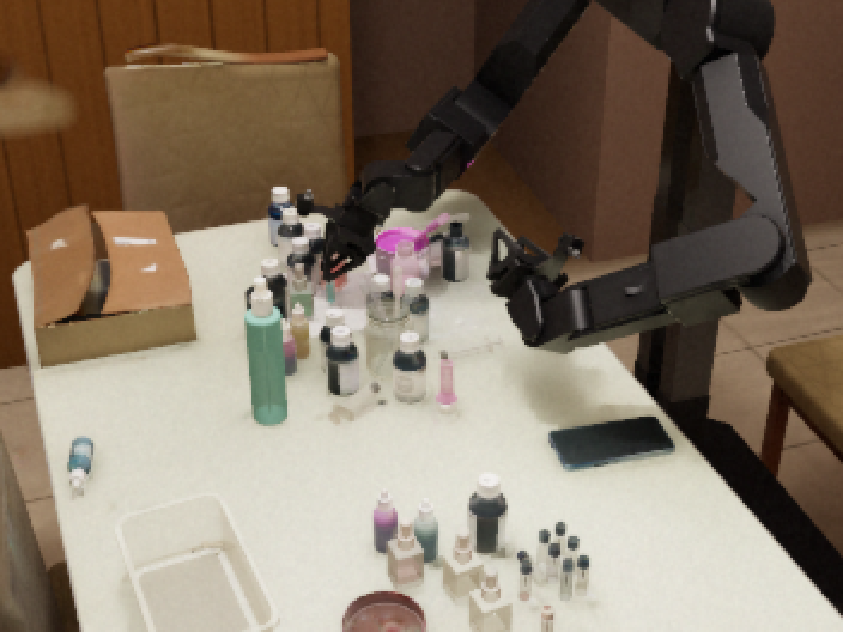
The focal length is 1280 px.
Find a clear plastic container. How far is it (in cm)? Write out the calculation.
Location: (152, 547)
Endpoints: (134, 594), (251, 555)
Size in pixels = sqrt((251 - 134)^2 + (594 - 555)^2) = 123 px
Physical size: about 13.6 cm
Distance = focal length * physical size / size in pixels = 1280 * 13.6 / 123 = 141.5 cm
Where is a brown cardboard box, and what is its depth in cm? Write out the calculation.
Location: (63, 245)
Endpoints: (33, 291), (184, 264)
Size in pixels = sqrt((184 - 33)^2 + (291 - 264)^2) = 153 px
Physical size: about 23.2 cm
Distance = focal length * physical size / size in pixels = 1280 * 23.2 / 153 = 194.1 cm
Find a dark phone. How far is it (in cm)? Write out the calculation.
Location: (626, 446)
Endpoints: (554, 452), (667, 433)
Size in pixels = sqrt((667 - 554)^2 + (452 - 433)^2) = 115 px
Physical size: about 16.5 cm
Distance = focal length * physical size / size in pixels = 1280 * 16.5 / 115 = 183.7 cm
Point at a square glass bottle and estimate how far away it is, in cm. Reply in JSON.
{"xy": [494, 604], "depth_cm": 144.0}
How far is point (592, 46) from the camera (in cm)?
363.5
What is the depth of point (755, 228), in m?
1.557
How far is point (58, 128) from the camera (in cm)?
311.9
